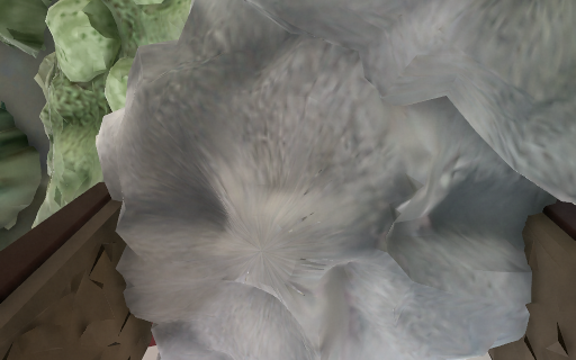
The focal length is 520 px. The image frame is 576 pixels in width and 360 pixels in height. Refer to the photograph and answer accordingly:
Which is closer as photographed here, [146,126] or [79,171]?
[146,126]

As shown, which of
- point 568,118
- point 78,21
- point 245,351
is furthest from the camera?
point 78,21

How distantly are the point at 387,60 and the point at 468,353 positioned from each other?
3.4cm

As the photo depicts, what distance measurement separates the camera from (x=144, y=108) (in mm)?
52

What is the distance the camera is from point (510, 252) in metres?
0.06

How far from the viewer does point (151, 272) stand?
58 mm

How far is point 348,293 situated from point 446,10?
3.1cm

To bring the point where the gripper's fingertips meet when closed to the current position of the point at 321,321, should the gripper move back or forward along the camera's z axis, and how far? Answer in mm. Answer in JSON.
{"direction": "back", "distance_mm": 17}

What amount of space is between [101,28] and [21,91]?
0.07m

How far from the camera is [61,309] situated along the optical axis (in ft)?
0.15

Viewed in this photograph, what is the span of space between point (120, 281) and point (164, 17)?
0.375ft

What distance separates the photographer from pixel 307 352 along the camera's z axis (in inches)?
2.18

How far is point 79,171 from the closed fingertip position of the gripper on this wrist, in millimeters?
121

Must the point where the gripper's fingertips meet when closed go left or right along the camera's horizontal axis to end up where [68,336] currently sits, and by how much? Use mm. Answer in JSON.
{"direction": "left", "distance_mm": 24}

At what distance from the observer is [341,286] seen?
0.06 m

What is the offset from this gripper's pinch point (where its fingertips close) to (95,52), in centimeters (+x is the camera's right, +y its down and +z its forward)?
(-6.3, -5.1, 9.0)

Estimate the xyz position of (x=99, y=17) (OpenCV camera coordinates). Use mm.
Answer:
(-58, -50, 161)

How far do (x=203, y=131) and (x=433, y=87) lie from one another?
0.02m

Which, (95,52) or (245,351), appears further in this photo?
(95,52)

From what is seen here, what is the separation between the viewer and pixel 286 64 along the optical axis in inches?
1.90

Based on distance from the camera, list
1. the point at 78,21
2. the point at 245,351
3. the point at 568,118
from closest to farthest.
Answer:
the point at 568,118 → the point at 245,351 → the point at 78,21

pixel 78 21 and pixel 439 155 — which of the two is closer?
pixel 439 155

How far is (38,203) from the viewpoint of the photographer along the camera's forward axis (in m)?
0.21

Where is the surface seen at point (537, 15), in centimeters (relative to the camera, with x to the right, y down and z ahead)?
(1.8, -1.2, 3.7)

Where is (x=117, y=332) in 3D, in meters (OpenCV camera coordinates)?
(-0.020, 0.018, 0.060)

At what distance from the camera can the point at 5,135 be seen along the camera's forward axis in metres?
0.20
